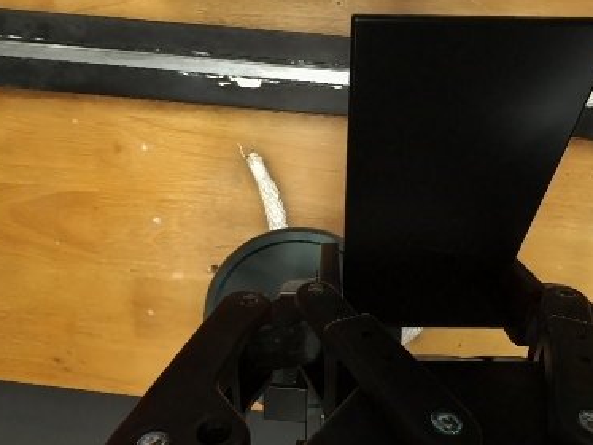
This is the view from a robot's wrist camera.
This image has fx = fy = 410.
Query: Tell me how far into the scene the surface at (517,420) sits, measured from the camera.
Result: about 72 mm
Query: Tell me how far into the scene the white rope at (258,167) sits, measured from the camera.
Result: about 389 mm
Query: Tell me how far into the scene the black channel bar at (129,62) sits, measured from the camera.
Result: about 409 mm
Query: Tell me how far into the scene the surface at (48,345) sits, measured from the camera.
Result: about 466 mm
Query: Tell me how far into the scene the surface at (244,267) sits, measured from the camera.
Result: about 235 mm
